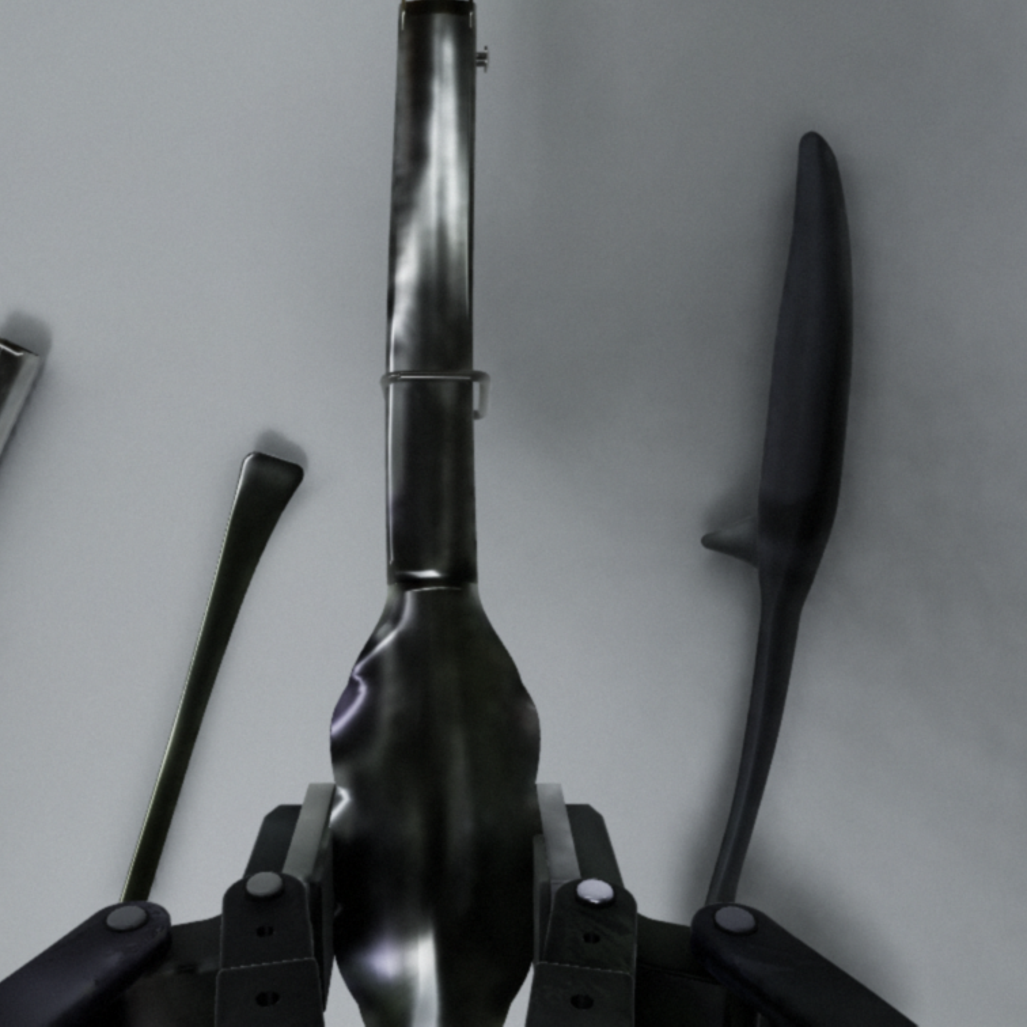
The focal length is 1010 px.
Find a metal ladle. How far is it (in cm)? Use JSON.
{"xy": [258, 485], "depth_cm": 32.5}
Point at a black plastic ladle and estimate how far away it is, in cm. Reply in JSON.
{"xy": [788, 539], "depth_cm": 29.3}
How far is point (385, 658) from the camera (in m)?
0.173
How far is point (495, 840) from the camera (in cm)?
16.5
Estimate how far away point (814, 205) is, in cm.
29.9
